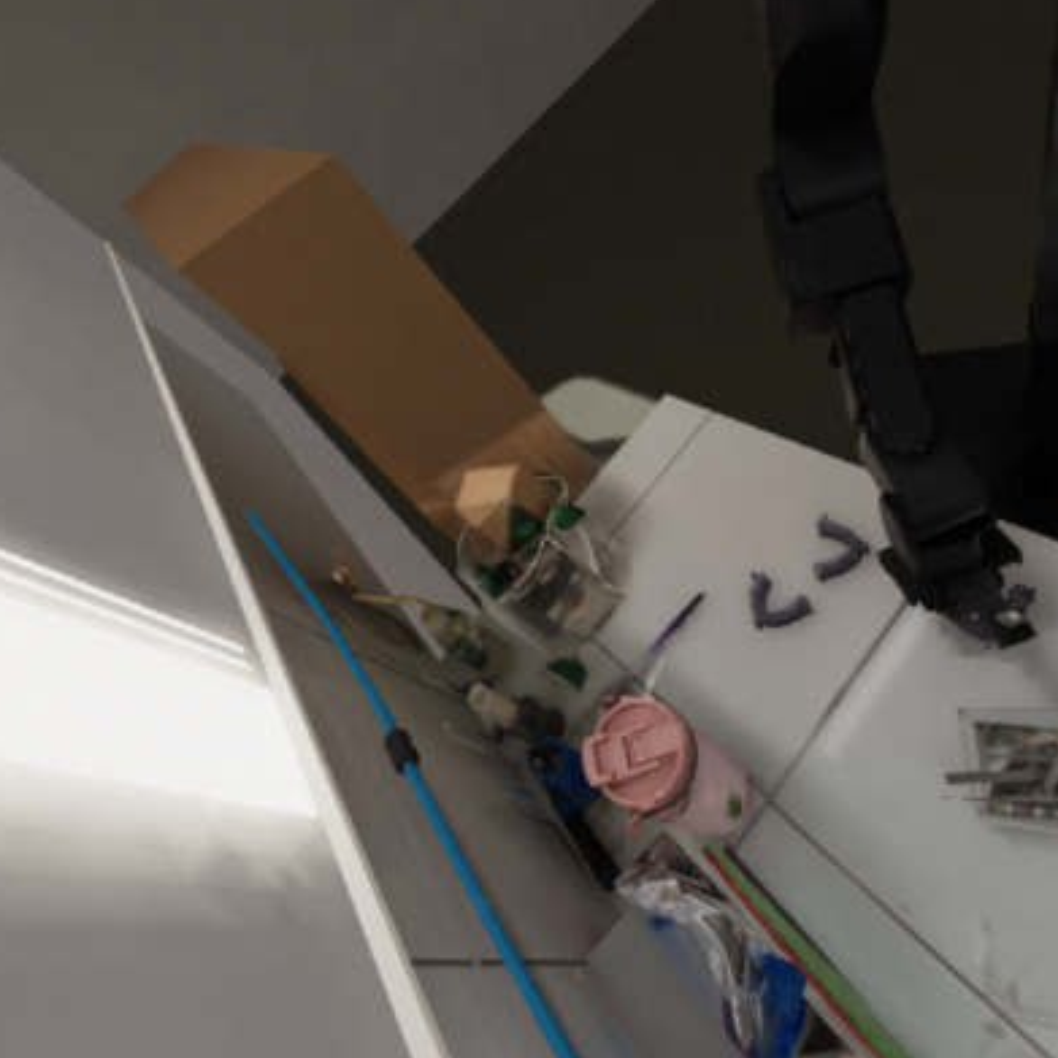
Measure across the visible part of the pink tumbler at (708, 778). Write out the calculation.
Real size ≈ 9.2 cm
Opposite edges: (696, 833), (716, 743)
Size in the image = √((716 - 696)² + (833 - 743)²) = 92 px
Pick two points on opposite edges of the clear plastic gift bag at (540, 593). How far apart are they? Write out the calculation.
Real size ≈ 16.8 cm
Opposite edges: (499, 624), (592, 555)
Size in the image = √((592 - 499)² + (624 - 555)²) = 116 px
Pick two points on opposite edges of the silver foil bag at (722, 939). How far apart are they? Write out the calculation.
Real size ≈ 6.1 cm
Opposite edges: (679, 973), (746, 921)
Size in the image = √((746 - 679)² + (973 - 921)²) = 85 px
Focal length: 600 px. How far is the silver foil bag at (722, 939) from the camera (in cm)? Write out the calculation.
Distance from the camera = focal length · real size / size in the image = 600 · 6.1 / 85 = 43.1 cm
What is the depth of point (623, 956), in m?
0.48
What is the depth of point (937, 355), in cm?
120.0
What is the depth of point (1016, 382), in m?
1.09
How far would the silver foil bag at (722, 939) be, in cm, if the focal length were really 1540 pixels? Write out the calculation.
Distance from the camera = focal length · real size / size in the image = 1540 · 6.1 / 85 = 110.5 cm
